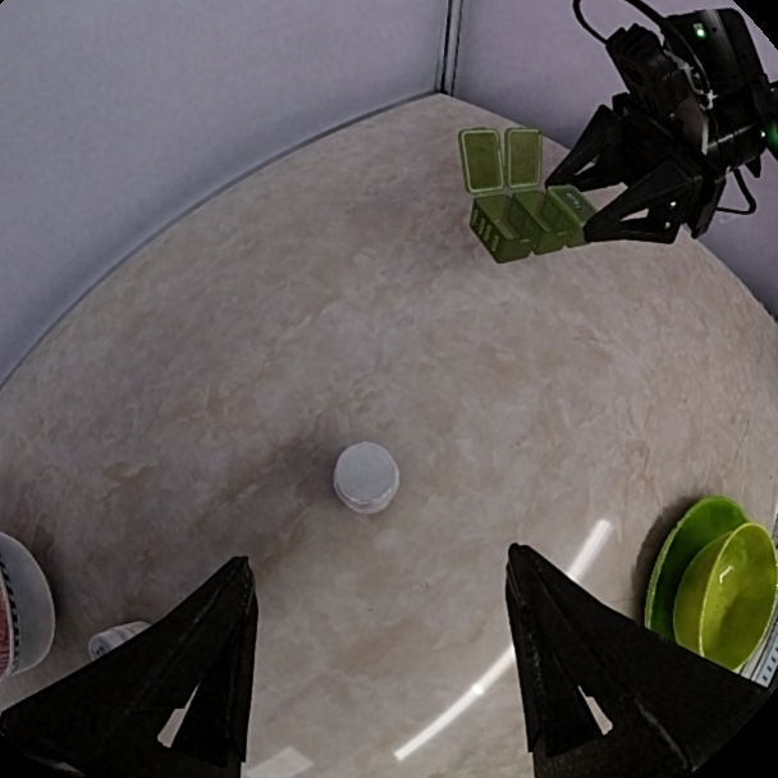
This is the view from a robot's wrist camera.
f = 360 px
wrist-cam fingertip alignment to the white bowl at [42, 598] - Left 23.0 cm, down 11.2 cm.
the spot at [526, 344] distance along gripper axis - 18.5 cm.
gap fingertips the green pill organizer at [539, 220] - 23.0 cm.
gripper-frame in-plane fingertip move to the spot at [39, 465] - Left 29.6 cm, down 7.2 cm.
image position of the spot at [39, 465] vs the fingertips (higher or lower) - Higher.
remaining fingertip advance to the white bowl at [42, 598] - 0.7 cm.
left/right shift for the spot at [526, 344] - Right 11.7 cm.
